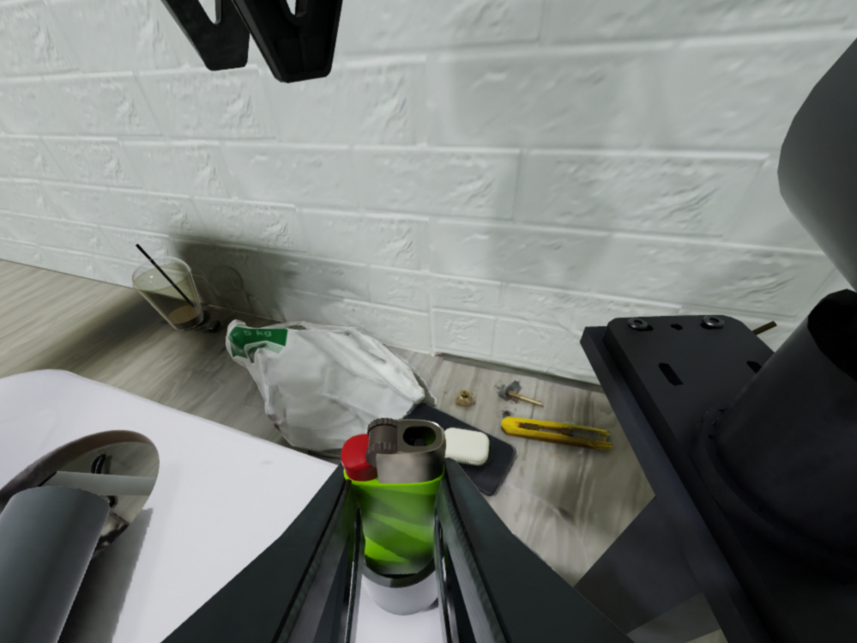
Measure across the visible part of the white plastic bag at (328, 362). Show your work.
Real size ≈ 18.8 cm
Opposite edges: (264, 402), (371, 337)
Size in pixels = √((371 − 264)² + (402 − 337)²) = 125 px
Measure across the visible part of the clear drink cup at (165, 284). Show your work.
Real size ≈ 9.4 cm
Opposite edges: (149, 302), (186, 264)
Size in pixels = √((186 − 149)² + (302 − 264)²) = 53 px
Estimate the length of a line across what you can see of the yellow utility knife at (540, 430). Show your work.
Real size ≈ 13.1 cm
Opposite edges: (501, 424), (605, 440)
Size in pixels = √((605 − 501)² + (440 − 424)²) = 105 px
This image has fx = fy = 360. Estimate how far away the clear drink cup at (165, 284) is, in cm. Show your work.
Distance from the camera = focal length × real size ÷ size in pixels = 360 × 9.4 ÷ 53 = 63.8 cm
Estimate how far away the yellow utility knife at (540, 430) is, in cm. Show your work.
Distance from the camera = focal length × real size ÷ size in pixels = 360 × 13.1 ÷ 105 = 44.9 cm
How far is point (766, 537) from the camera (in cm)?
11.3
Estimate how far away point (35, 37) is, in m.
0.485
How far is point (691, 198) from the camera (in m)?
0.341
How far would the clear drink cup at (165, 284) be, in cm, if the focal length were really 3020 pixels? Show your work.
Distance from the camera = focal length × real size ÷ size in pixels = 3020 × 9.4 ÷ 53 = 535.6 cm
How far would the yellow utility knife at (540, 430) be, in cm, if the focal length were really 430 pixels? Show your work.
Distance from the camera = focal length × real size ÷ size in pixels = 430 × 13.1 ÷ 105 = 53.6 cm
